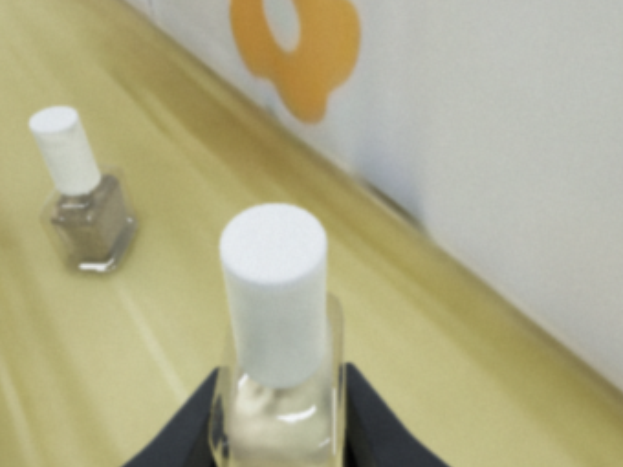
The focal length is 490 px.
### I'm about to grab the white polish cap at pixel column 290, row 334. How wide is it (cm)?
1.4 cm

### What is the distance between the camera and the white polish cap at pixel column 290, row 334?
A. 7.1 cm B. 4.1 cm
A

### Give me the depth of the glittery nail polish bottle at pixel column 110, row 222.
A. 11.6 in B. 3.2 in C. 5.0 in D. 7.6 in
D

